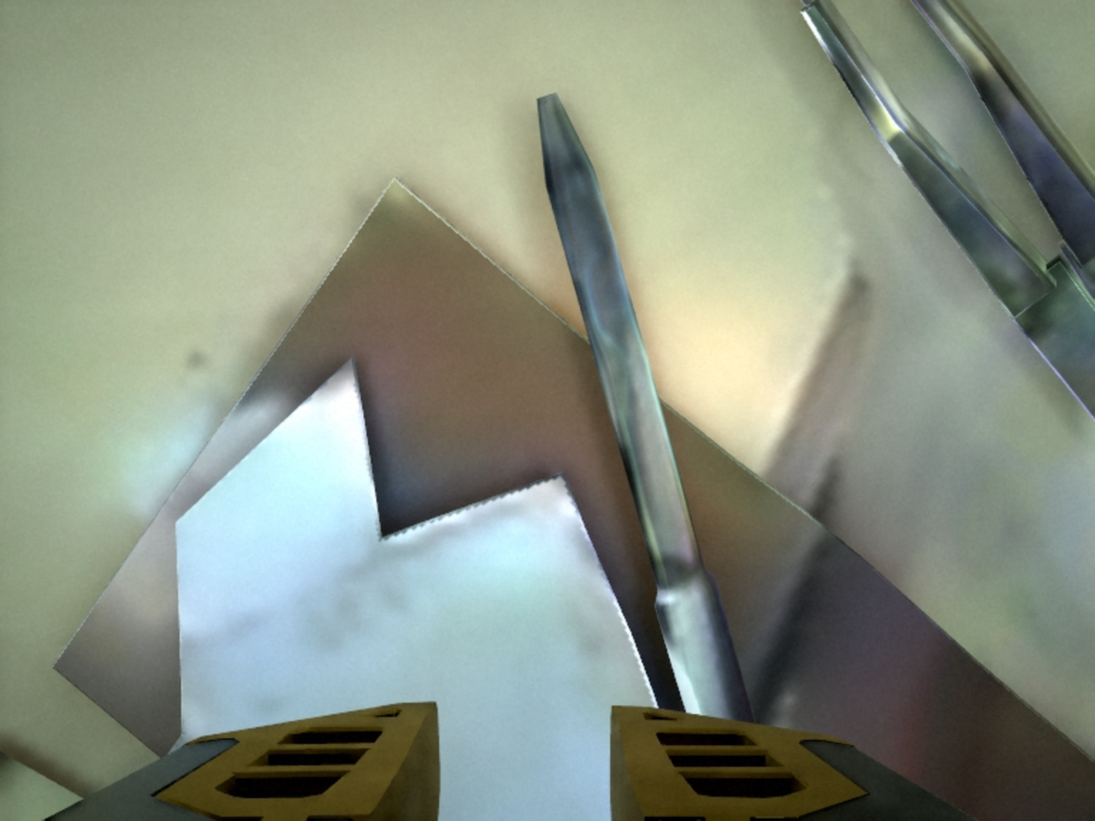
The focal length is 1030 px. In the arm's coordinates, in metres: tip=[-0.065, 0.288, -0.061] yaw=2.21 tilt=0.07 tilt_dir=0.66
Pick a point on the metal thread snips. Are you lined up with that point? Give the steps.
Metal thread snips: at (1057, 314)
Going straight down, the gripper lands at: (527, 663)
Error right in the picture ≈ 0.080 m
Error up in the picture ≈ 0.057 m
Picture right, in the arm's axes = (cos(yaw), sin(yaw)) = (cos(2.21), sin(2.21)) = (-0.597, 0.803)
Picture up, in the arm's axes = (-sin(yaw), cos(yaw)) = (-0.803, -0.597)
Move = error right × picture right + error up × picture up = 0.080 × (-0.597, 0.803) + 0.057 × (-0.803, -0.597) = (-0.094, 0.030) m
Goal = tip + move = (-0.065, 0.288) + (-0.094, 0.030) = (-0.159, 0.318) m
Distance to move = √((-0.094)² + 0.030²) = 0.099 m
Lined up (within 0.02 m)? 0.099 ≥ 0.02, so no
